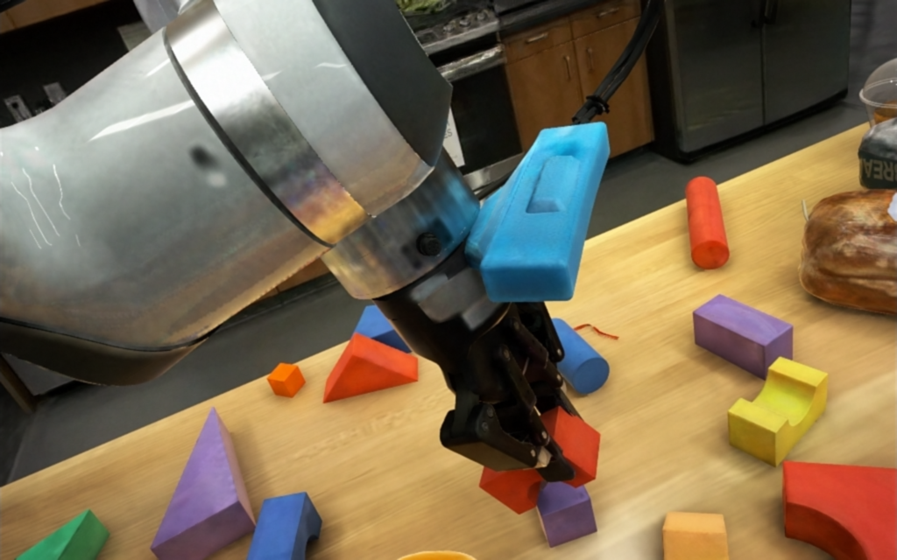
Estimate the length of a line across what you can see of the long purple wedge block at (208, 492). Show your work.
Physical size ≈ 7.2 cm
Edges: (179, 480), (252, 511)
Size in pixels = √((252 − 179)² + (511 − 480)²) = 79 px
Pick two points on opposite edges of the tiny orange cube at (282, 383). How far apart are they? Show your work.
Physical size ≈ 3.9 cm
Edges: (274, 392), (298, 368)
Size in pixels = √((298 − 274)² + (392 − 368)²) = 34 px
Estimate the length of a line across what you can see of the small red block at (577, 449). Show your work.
Physical size ≈ 4.6 cm
Edges: (565, 411), (588, 482)
Size in pixels = √((588 − 565)² + (482 − 411)²) = 75 px
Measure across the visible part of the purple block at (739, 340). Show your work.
Physical size ≈ 5.2 cm
Edges: (729, 362), (755, 309)
Size in pixels = √((755 − 729)² + (362 − 309)²) = 59 px
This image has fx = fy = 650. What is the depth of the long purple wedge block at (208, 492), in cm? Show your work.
Depth = focal length × physical size / size in pixels = 650 × 7.2 / 79 = 59.2 cm
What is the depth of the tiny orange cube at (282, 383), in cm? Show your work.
Depth = focal length × physical size / size in pixels = 650 × 3.9 / 34 = 74.6 cm
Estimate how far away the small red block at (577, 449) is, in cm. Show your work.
Depth = focal length × physical size / size in pixels = 650 × 4.6 / 75 = 39.9 cm
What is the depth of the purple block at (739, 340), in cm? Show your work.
Depth = focal length × physical size / size in pixels = 650 × 5.2 / 59 = 57.3 cm
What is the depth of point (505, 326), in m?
0.39
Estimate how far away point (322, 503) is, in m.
0.57
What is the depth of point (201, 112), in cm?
19.4
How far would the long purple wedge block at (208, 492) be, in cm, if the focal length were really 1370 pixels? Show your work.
Depth = focal length × physical size / size in pixels = 1370 × 7.2 / 79 = 124.9 cm
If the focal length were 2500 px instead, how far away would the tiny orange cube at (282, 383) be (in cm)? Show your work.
Depth = focal length × physical size / size in pixels = 2500 × 3.9 / 34 = 286.8 cm
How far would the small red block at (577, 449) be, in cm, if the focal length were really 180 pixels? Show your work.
Depth = focal length × physical size / size in pixels = 180 × 4.6 / 75 = 11.0 cm
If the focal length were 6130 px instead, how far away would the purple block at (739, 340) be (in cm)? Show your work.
Depth = focal length × physical size / size in pixels = 6130 × 5.2 / 59 = 540.3 cm
